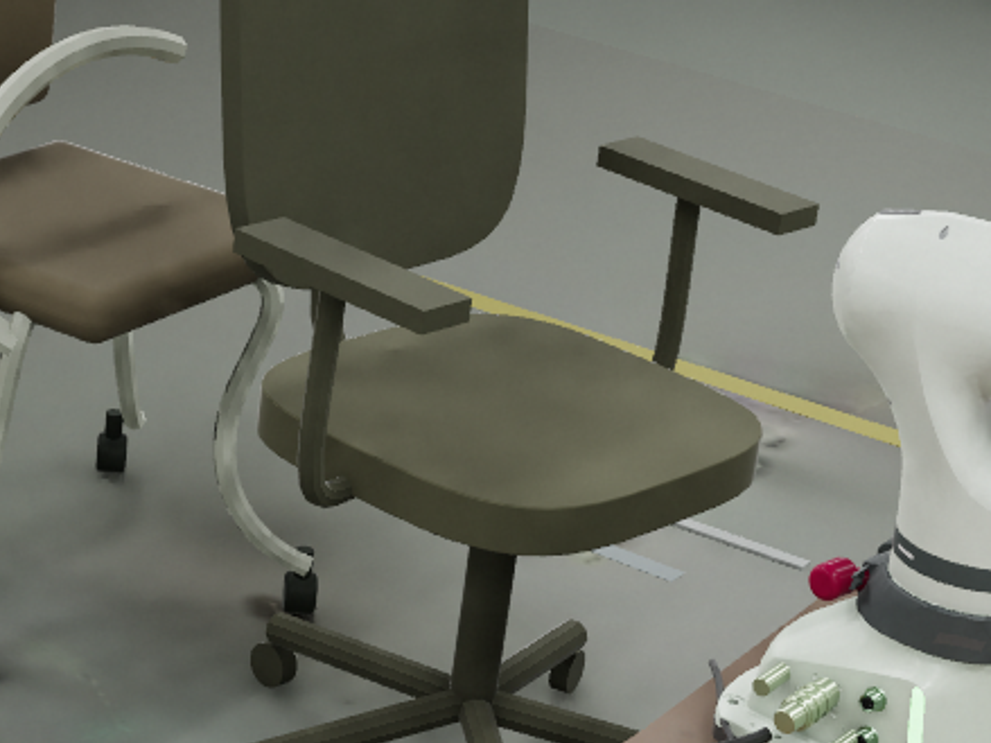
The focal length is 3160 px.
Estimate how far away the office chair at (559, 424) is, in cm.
344.2
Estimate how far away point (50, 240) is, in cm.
370.4
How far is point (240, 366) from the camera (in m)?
3.838
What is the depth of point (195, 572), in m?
4.051
